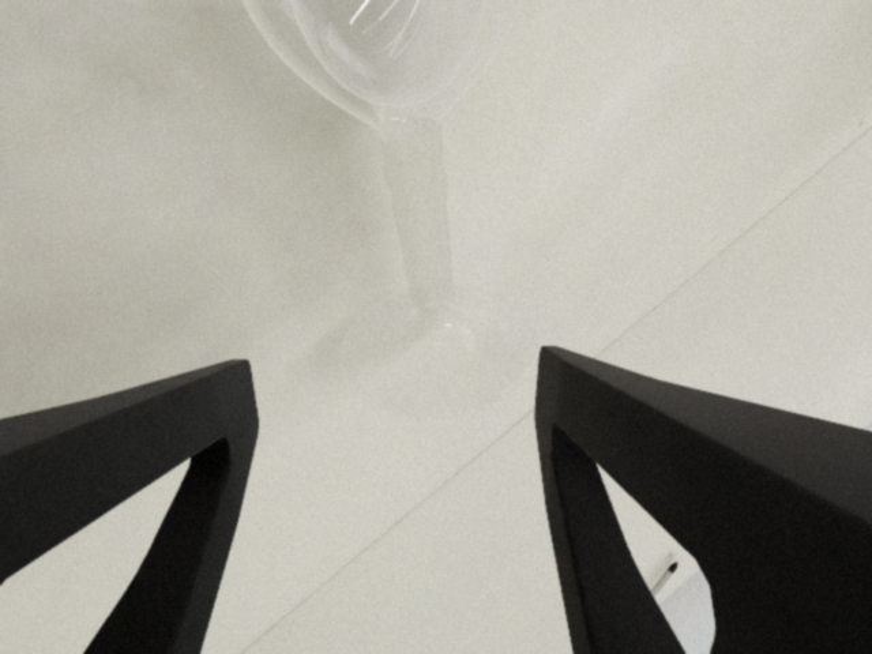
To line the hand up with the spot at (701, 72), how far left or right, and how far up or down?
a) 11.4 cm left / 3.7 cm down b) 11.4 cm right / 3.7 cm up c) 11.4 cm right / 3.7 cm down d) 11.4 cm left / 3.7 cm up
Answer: b) 11.4 cm right / 3.7 cm up
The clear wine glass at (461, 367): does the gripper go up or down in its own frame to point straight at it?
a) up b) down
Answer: b) down
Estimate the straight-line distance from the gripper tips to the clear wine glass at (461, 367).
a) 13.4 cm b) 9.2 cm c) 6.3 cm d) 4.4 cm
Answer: b) 9.2 cm
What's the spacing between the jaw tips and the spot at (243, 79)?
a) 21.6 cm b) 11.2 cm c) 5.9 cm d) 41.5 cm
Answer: b) 11.2 cm
